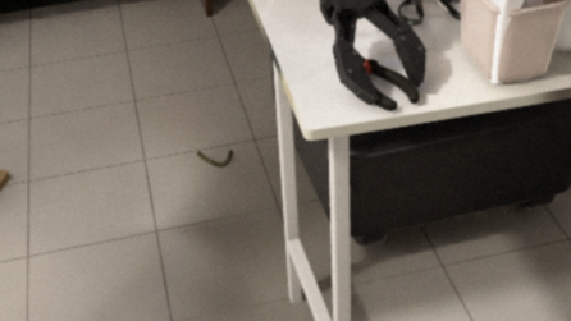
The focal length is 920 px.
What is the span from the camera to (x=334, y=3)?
1.229 meters

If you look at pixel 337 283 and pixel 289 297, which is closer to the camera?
pixel 337 283

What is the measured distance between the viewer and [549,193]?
2.019 m

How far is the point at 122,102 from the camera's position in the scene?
263.8cm

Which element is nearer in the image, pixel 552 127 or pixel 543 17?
pixel 543 17

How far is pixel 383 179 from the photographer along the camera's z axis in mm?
1864

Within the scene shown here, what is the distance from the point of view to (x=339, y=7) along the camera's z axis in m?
1.223

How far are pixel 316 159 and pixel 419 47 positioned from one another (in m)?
0.755

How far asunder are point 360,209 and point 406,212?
0.353 feet

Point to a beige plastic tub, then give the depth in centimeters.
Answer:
(528, 41), 122.1 centimeters

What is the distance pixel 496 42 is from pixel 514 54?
0.032m

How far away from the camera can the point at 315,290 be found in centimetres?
172.5

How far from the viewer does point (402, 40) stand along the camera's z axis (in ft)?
4.102

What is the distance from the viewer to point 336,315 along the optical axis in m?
1.482

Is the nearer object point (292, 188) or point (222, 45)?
point (292, 188)

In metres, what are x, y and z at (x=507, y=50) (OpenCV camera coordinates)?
(0.297, -0.147, 1.224)

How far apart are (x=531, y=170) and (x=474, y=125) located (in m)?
0.195

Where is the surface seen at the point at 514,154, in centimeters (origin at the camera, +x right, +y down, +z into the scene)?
(47.9, -1.3, 191.8)
